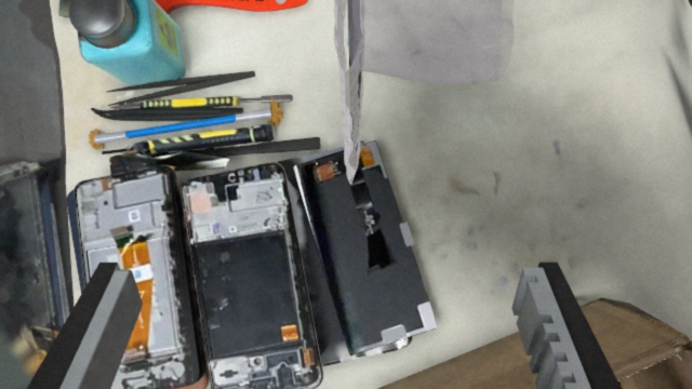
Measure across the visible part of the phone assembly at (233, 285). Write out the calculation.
Physical size ≈ 7.6 cm
Endpoints: (195, 293), (304, 273)
Apparent size = sqrt((304 - 195)^2 + (293 - 273)^2) = 111 px
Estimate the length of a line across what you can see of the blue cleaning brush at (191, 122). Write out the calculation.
Physical size ≈ 15.2 cm
Endpoints: (89, 136), (281, 110)
Apparent size = sqrt((281 - 89)^2 + (136 - 110)^2) = 194 px
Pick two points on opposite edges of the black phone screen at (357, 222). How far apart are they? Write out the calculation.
Physical size ≈ 14.3 cm
Endpoints: (336, 152), (394, 341)
Apparent size = sqrt((394 - 336)^2 + (341 - 152)^2) = 198 px
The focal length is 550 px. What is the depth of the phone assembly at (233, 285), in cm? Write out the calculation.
Depth = focal length * physical size / apparent size = 550 * 7.6 / 111 = 37.7 cm
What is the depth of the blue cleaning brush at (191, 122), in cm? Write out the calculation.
Depth = focal length * physical size / apparent size = 550 * 15.2 / 194 = 43.1 cm
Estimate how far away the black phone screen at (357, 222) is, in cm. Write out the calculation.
Depth = focal length * physical size / apparent size = 550 * 14.3 / 198 = 39.7 cm
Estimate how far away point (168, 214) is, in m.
0.38
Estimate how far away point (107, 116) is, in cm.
43.4
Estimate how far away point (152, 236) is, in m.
0.38
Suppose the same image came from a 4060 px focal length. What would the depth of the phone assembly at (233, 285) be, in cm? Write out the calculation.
Depth = focal length * physical size / apparent size = 4060 * 7.6 / 111 = 278.0 cm
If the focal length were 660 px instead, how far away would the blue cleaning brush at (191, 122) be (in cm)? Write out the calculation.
Depth = focal length * physical size / apparent size = 660 * 15.2 / 194 = 51.7 cm
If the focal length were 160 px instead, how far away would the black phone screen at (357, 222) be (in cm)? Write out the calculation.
Depth = focal length * physical size / apparent size = 160 * 14.3 / 198 = 11.6 cm
